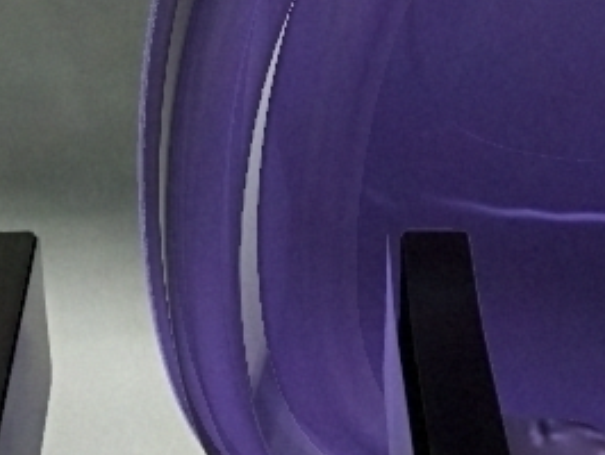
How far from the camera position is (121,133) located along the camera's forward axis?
24.1 centimetres

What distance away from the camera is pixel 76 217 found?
0.257 metres

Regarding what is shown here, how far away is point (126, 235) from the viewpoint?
0.261 metres

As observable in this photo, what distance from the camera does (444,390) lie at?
140 mm

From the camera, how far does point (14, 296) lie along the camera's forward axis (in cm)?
14.9

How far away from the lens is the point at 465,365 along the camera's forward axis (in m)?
0.143

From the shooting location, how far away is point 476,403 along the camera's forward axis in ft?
0.454

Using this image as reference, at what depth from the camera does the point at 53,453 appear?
317 millimetres

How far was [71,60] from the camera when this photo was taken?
0.228 metres
